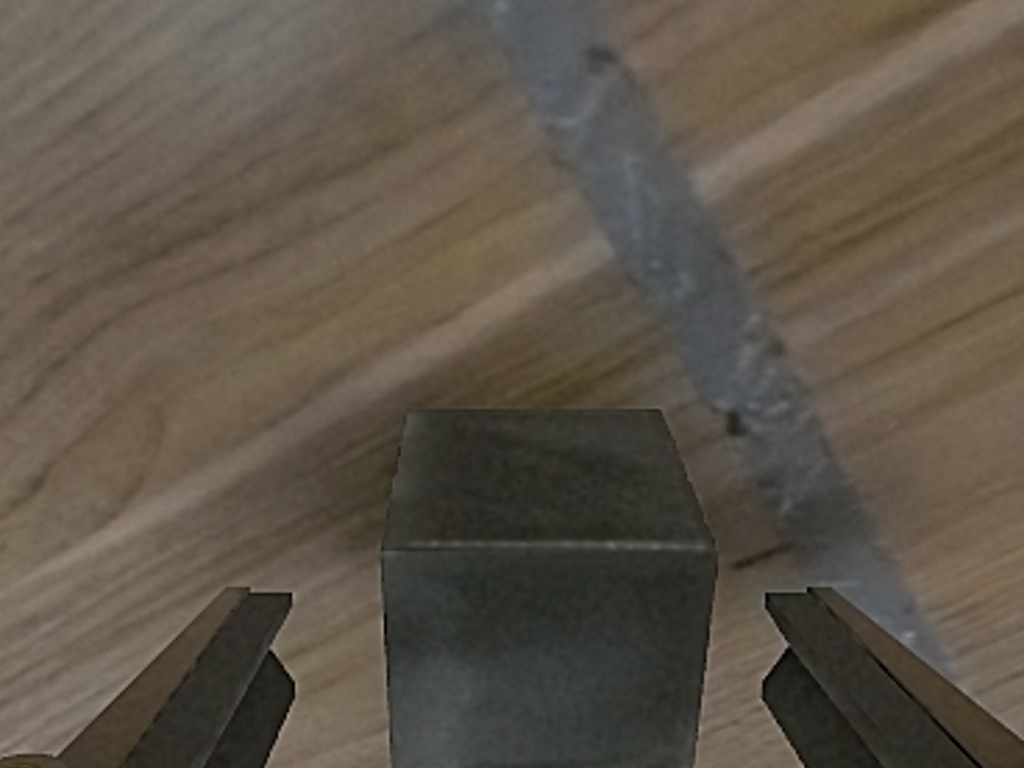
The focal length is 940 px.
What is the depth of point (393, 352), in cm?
19.5
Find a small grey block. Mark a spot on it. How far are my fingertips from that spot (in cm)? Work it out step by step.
Where the fingertips would meet: pixel (525, 613), depth ~ 18.0 cm
Small grey block: pixel (516, 658), depth ~ 15.9 cm
Forward = object depth - fingertip depth = 15.9 - 18.0 = -2.1 cm
Right of the fingertips ~ -0.2 cm
Down from the fingertips ~ 0.3 cm
Straight-line distance = sqrt(forward**2 + right**2 + down**2) = sqrt((-2.1)**2 + (-0.2)**2 + 0.3**2) = 2.1 cm
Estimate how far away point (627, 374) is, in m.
0.197
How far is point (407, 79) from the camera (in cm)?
17.3
